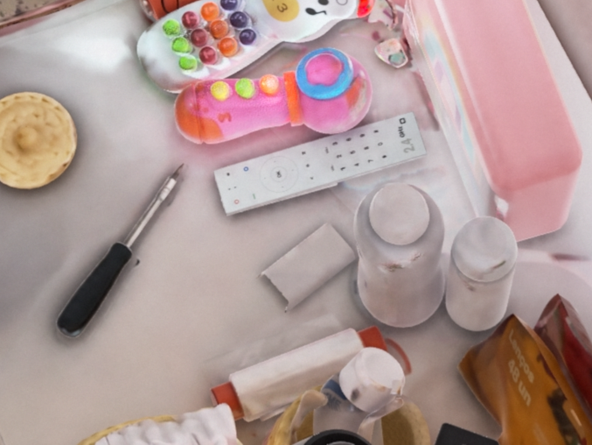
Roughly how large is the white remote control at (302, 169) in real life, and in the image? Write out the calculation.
Real size ≈ 16.0 cm
Opposite edges: (219, 194), (421, 134)
Size in the image = √((421 - 219)² + (194 - 134)²) = 211 px
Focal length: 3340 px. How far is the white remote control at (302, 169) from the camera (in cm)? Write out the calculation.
Distance = focal length · real size / size in the image = 3340 · 16.0 / 211 = 253.3 cm
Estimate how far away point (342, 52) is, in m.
2.528
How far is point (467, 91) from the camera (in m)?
2.421
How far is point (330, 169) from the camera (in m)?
2.532
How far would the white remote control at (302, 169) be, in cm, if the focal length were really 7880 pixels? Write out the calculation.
Distance = focal length · real size / size in the image = 7880 · 16.0 / 211 = 597.5 cm
